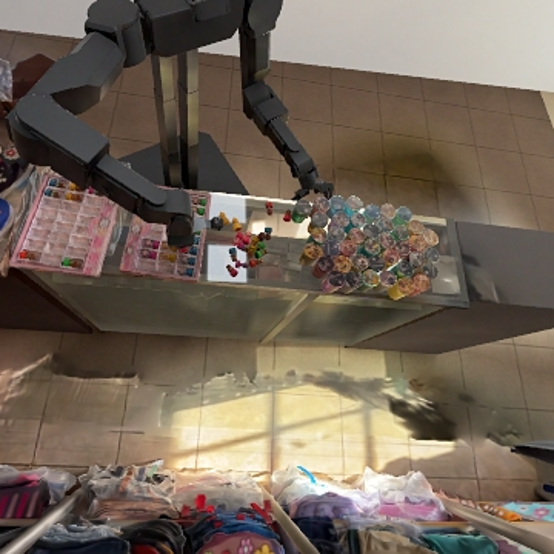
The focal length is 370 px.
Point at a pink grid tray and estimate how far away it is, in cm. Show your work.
Location: (56, 226)
Opposite edges: (26, 218), (109, 242)
Span in the image = sqrt((109 - 26)^2 + (242 - 218)^2) = 86 px
Real span ≈ 23.0 cm
Distance from the camera = focal length * real span / span in the image = 370 * 23.0 / 86 = 99.0 cm
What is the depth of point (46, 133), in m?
0.687
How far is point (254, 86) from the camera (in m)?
1.315
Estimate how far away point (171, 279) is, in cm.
100.2
